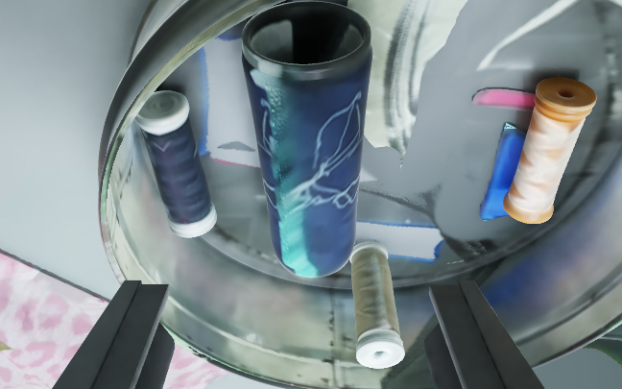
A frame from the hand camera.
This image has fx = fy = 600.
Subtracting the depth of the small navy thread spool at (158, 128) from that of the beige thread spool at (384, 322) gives 3.8 centimetres.
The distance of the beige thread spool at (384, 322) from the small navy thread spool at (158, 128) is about 11.6 centimetres.
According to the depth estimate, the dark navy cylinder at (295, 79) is 17.1 centimetres from the camera.
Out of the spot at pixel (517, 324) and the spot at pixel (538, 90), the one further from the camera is the spot at pixel (517, 324).
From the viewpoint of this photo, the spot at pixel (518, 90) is 22.2 centimetres away.
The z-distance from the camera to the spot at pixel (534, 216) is 23.7 centimetres.
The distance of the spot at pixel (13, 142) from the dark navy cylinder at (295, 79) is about 13.2 centimetres.
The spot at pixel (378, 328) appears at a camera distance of 24.1 centimetres.
